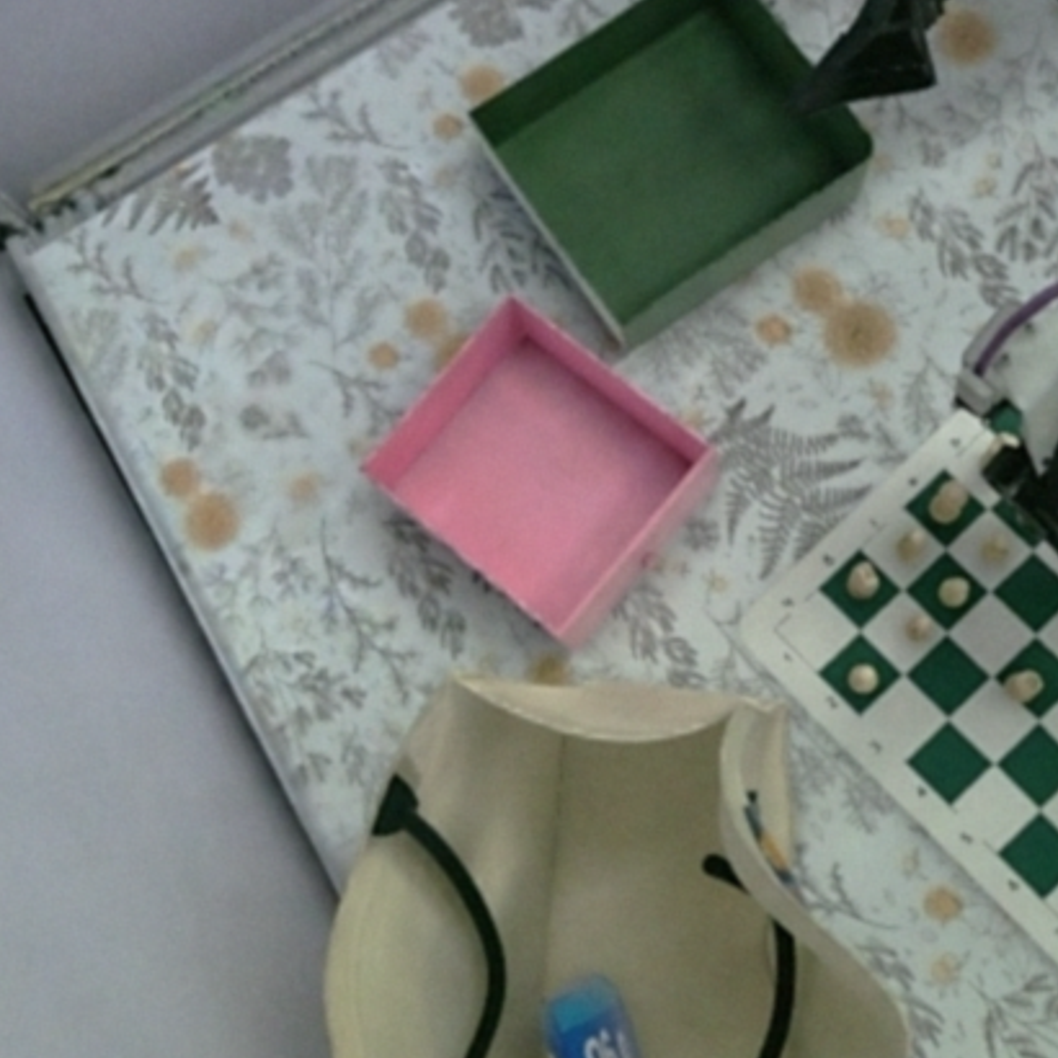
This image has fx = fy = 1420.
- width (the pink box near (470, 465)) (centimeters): 17.9
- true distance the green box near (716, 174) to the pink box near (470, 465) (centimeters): 26.0
